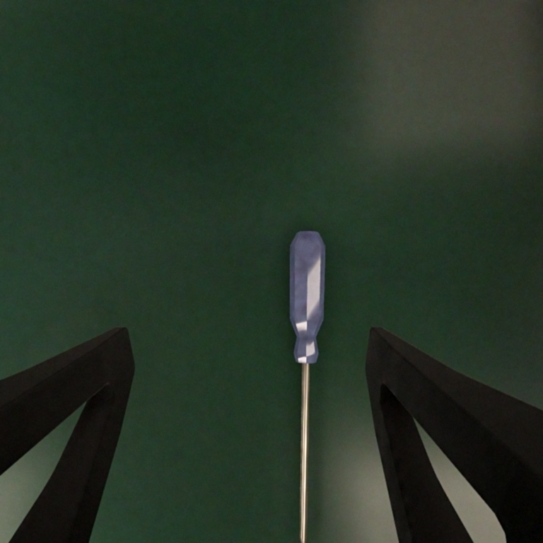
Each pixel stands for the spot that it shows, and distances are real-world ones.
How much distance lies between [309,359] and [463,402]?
4.82 inches

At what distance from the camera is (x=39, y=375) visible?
7.1 cm

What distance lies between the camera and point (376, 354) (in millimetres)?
99

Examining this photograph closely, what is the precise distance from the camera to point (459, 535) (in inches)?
3.09

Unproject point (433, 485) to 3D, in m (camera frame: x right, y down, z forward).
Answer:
(0.033, 0.043, 0.084)

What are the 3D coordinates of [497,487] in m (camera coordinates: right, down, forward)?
(0.027, 0.026, 0.050)

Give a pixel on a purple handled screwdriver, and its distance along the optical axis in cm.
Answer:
(305, 279), 18.0 cm

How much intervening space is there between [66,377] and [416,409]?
0.063 metres

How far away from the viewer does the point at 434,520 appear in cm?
8.0

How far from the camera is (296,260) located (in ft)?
0.599

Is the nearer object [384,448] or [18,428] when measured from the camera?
[18,428]

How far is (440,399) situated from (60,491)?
75mm

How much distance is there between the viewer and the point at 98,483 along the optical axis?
90 millimetres

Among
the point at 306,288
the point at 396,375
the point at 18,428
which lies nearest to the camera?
the point at 18,428

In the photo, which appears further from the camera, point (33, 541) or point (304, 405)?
point (304, 405)

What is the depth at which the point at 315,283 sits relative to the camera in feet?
0.594

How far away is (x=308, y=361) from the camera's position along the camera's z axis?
7.11 inches
